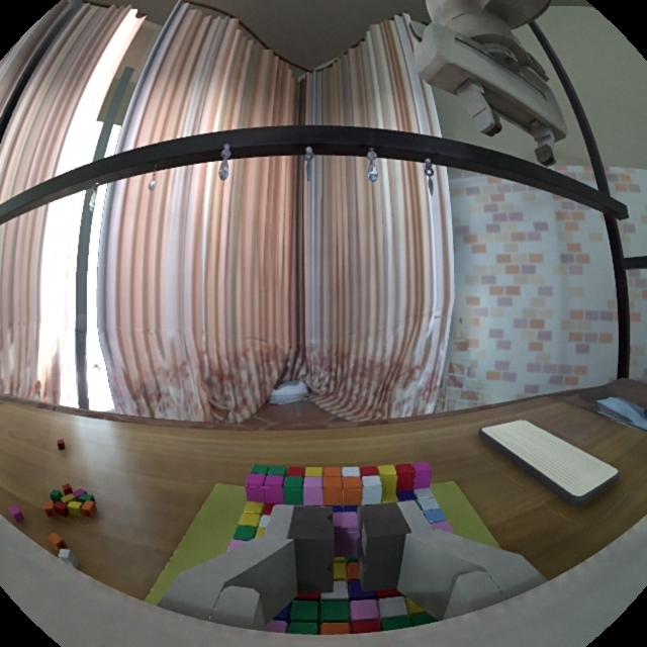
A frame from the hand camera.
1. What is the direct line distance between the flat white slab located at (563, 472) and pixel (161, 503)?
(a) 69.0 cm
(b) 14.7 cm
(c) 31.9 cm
c
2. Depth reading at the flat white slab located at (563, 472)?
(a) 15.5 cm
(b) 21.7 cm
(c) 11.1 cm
a
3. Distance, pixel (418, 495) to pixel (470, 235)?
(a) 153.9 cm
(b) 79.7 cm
a
